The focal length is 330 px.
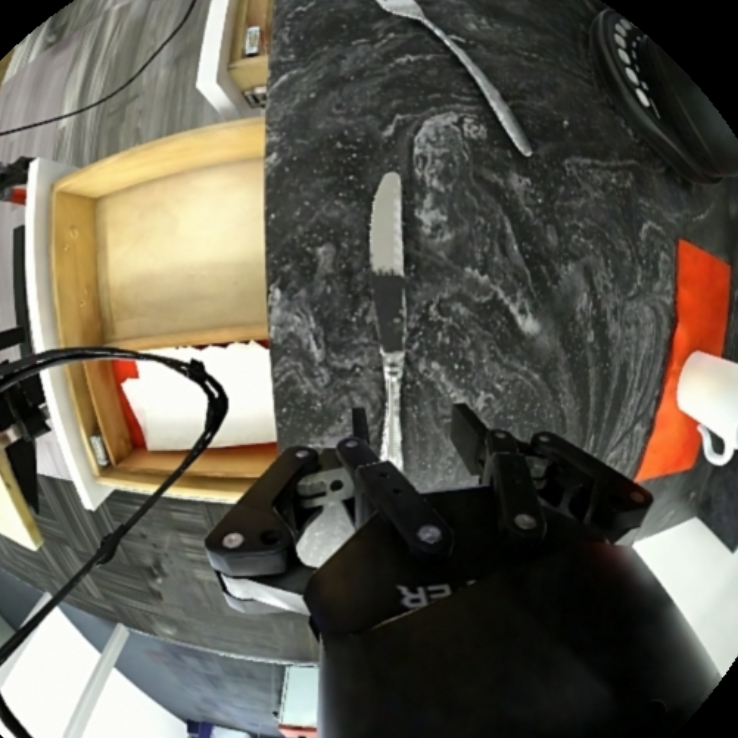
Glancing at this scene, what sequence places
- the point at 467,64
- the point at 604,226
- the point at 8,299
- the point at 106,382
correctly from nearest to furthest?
the point at 467,64 < the point at 604,226 < the point at 106,382 < the point at 8,299

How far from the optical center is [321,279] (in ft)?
0.627

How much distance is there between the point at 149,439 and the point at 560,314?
45.9 centimetres

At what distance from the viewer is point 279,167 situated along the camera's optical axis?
170 mm

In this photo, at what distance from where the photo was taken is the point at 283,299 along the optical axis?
19.3 centimetres

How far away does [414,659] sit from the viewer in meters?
0.030

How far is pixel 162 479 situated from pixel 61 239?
31.0 centimetres

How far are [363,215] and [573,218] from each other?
0.492 feet

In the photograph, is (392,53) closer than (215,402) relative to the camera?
No

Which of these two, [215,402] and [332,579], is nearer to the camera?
[332,579]

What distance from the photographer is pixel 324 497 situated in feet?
0.377

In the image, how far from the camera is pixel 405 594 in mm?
58

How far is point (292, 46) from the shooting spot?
144mm

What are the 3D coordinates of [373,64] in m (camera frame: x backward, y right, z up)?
(-0.153, 0.010, 0.203)

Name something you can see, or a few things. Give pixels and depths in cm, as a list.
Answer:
- silver fork [507, 115]: 16.1 cm
- orange-red napkin [682, 445]: 24.9 cm
- silver knife [395, 318]: 19.5 cm
- white mug [698, 389]: 19.8 cm

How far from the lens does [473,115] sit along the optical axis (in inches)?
6.55

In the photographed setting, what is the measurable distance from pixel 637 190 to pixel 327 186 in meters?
0.249

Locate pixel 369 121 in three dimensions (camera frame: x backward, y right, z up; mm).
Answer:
(-166, 4, 155)
